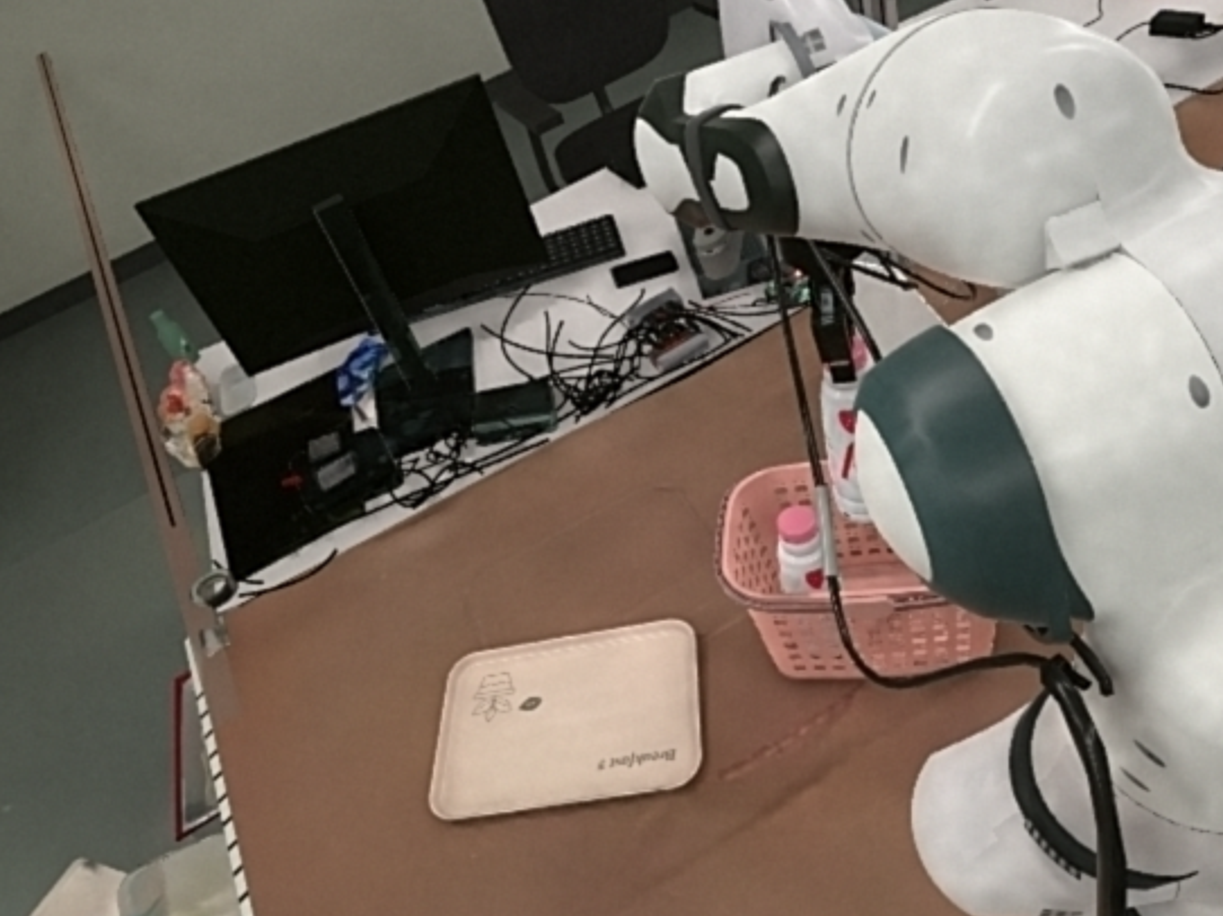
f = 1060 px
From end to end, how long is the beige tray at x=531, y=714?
About 0.31 m
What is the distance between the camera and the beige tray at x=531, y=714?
About 1.22 m
